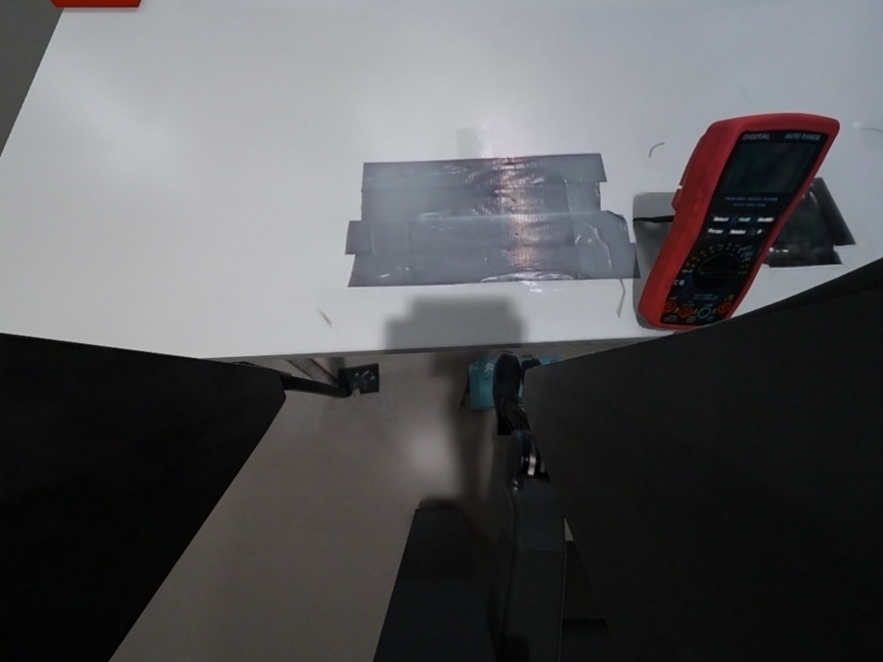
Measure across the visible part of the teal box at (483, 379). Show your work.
True size ≈ 16.4 cm
Edges: (483, 359), (483, 409)
Apparent size = 409 - 359 = 50 px
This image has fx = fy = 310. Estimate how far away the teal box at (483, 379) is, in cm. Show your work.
Depth = focal length * true size / apparent size = 310 * 16.4 / 50 = 101.7 cm
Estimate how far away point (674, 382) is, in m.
0.035
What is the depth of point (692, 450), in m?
0.033
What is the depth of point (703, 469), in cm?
3.2
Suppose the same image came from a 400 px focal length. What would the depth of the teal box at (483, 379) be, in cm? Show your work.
Depth = focal length * true size / apparent size = 400 * 16.4 / 50 = 131.2 cm
